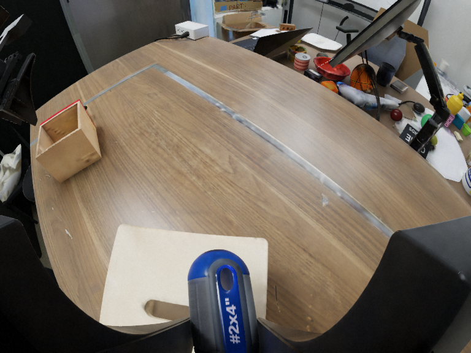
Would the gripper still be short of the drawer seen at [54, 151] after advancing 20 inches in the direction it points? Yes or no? no
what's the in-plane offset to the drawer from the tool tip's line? 12.9 inches to the left, 3.4 inches up
